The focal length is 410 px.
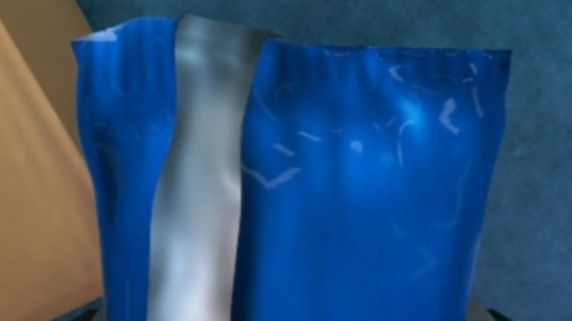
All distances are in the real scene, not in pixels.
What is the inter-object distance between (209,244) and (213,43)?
0.087 feet

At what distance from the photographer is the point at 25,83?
0.355ft

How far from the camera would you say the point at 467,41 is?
16.6 cm

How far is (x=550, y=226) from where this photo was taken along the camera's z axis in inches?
7.14

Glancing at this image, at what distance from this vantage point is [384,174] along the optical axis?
56 mm

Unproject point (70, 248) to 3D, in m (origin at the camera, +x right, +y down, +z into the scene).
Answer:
(-0.062, 0.026, 0.117)

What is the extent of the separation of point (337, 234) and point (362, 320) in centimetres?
1.4

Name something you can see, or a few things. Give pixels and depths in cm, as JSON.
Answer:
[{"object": "blue packet", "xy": [251, 305], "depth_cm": 5.7}]

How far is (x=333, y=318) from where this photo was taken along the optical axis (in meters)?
0.059

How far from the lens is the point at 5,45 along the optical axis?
10.6cm

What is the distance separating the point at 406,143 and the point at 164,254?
3.6 cm

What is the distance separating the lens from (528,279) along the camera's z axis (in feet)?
0.610

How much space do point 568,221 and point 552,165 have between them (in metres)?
0.027

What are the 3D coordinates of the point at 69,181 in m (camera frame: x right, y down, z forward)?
(-0.061, 0.006, 0.113)

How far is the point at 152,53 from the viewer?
5.6 cm
